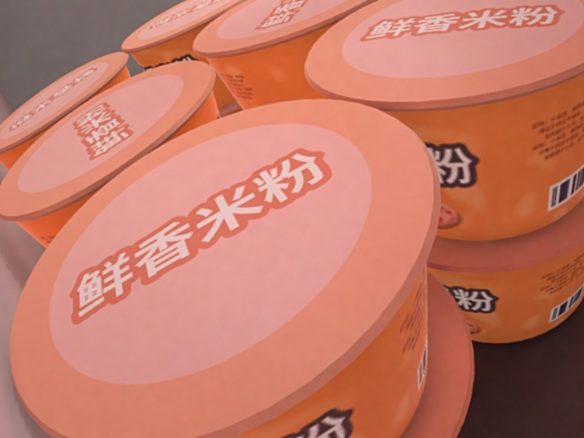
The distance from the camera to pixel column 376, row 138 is 6 inches.
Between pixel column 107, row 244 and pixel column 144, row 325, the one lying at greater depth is pixel column 107, row 244.
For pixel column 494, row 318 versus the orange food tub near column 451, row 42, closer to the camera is the orange food tub near column 451, row 42.
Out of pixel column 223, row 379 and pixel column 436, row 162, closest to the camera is pixel column 223, row 379.
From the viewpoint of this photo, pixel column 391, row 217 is 5 inches away.
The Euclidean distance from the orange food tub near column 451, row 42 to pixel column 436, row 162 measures 2 inches.
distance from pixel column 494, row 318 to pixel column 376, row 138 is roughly 5 inches
